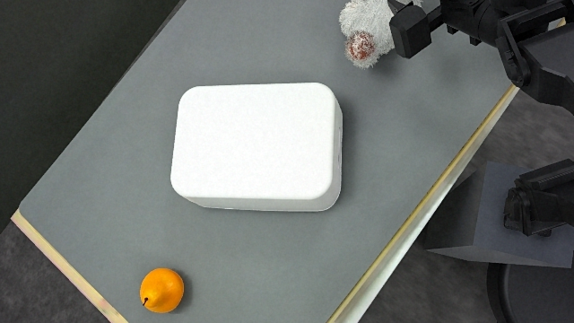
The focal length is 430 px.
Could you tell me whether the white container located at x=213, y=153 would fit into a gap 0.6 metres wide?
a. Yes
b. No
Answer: a
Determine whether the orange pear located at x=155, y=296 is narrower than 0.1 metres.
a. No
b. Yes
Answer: b
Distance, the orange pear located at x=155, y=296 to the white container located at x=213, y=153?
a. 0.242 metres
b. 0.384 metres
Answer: a
